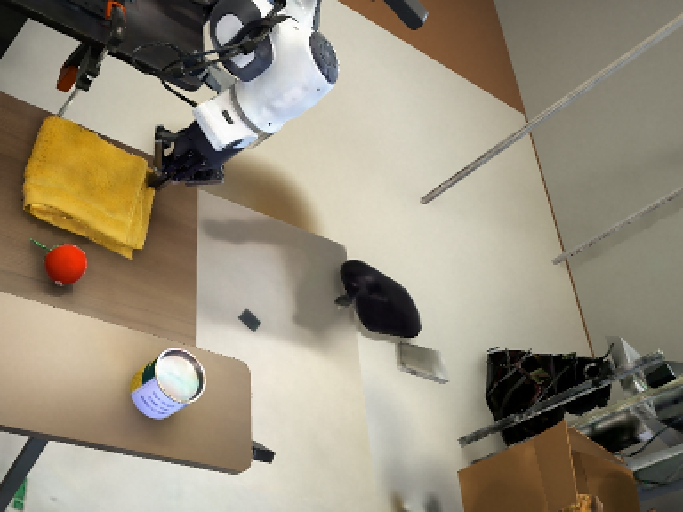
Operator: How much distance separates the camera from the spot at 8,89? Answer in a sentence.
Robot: It's 2.13 m away.
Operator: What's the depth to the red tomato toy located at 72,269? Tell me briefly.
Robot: Looks like 1.09 m.
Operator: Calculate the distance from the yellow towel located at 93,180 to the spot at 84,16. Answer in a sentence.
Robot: I get 0.27 m.
